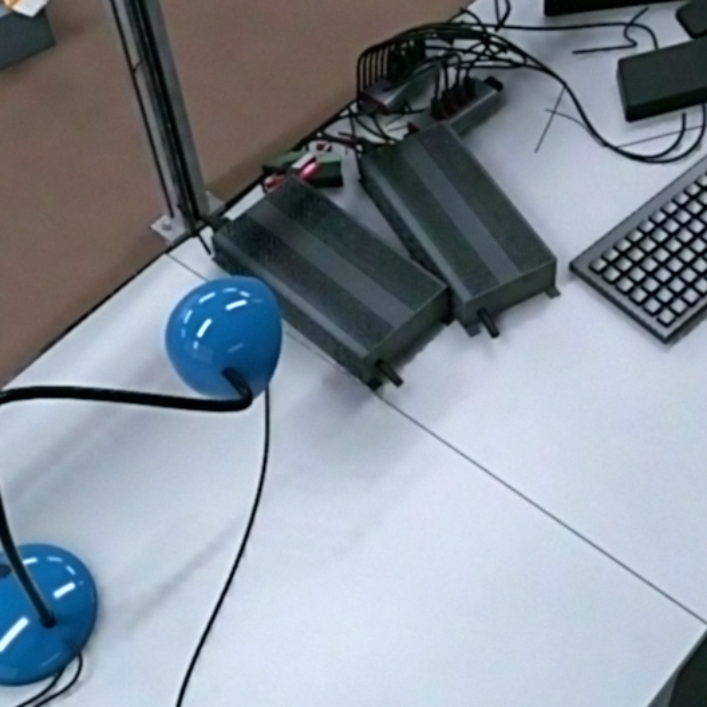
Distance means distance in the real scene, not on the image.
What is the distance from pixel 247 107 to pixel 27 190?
283mm

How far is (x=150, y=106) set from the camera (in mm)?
1365

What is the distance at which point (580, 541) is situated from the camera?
129.5 centimetres

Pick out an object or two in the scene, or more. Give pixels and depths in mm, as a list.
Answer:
- keyboard (675, 285): 1424 mm
- power supply (313, 243): 1454 mm
- blue lamp (206, 335): 1145 mm

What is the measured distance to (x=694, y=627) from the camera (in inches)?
48.87

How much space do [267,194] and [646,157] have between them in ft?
1.444

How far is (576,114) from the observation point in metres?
1.602

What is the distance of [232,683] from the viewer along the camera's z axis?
124.1 cm

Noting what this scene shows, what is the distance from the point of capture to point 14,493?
1.365m

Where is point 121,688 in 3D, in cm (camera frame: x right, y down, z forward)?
(-20.9, 30.0, 124.5)

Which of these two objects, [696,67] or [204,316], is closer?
[204,316]

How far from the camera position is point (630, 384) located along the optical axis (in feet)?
4.550

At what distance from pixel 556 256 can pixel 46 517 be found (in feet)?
1.986

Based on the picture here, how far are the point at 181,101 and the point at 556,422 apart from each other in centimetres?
50.7

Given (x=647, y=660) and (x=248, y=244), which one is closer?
(x=647, y=660)

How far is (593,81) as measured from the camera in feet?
5.352

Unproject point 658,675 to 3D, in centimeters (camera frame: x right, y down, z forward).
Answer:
(26.7, 28.1, 121.9)

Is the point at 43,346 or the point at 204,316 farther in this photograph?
the point at 43,346
